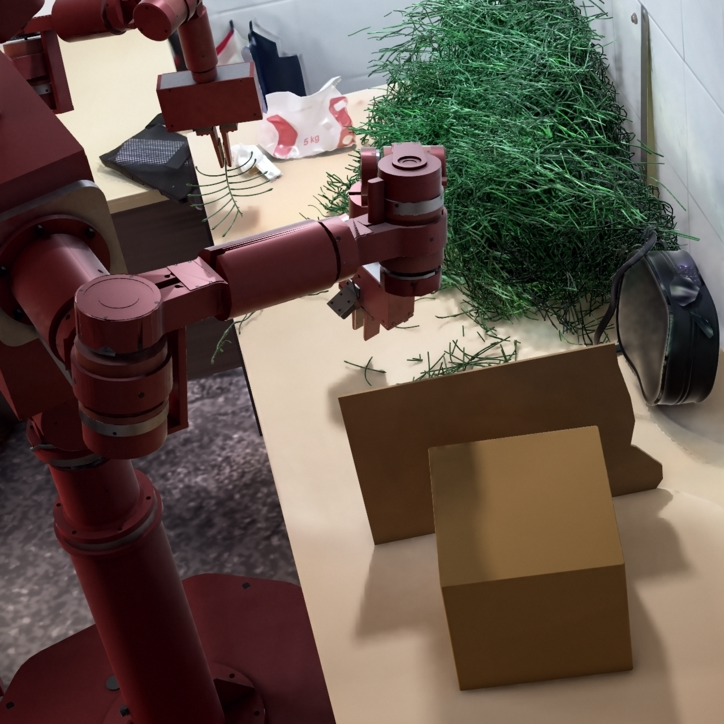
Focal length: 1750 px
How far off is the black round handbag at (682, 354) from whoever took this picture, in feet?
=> 6.9
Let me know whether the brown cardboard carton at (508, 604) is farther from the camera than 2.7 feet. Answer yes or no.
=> yes
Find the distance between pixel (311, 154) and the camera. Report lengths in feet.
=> 9.0
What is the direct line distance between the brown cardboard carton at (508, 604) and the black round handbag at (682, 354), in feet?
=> 1.5
